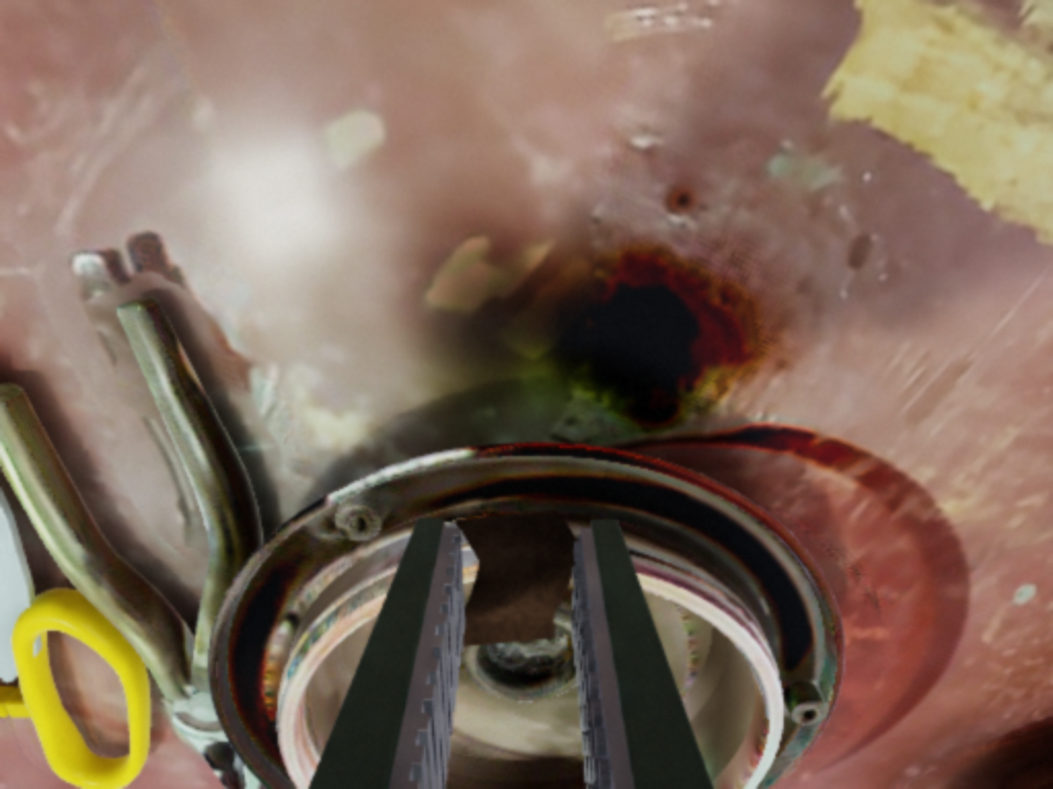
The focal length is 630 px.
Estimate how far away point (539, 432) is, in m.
0.187
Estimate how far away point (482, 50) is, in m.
0.140
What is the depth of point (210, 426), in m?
0.172
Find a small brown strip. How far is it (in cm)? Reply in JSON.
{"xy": [521, 607], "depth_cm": 11.6}
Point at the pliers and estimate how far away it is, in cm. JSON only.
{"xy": [107, 570], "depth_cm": 19.2}
